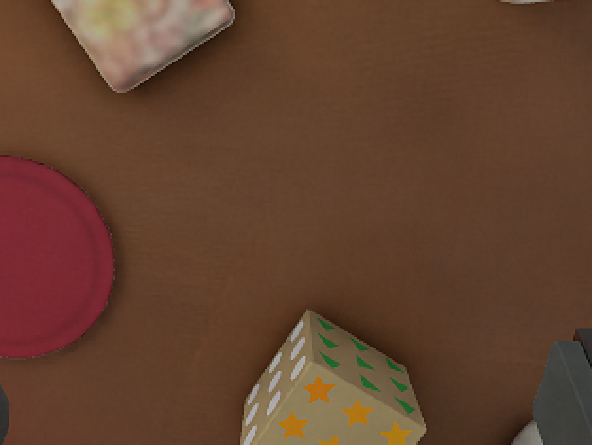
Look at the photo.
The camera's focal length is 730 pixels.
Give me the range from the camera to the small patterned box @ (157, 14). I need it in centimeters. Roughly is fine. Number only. 27
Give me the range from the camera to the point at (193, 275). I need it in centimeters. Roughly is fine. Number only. 32
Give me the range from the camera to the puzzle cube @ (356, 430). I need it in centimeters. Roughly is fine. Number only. 28
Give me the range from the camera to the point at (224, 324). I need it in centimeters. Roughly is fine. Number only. 32
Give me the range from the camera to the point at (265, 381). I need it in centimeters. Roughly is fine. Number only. 32
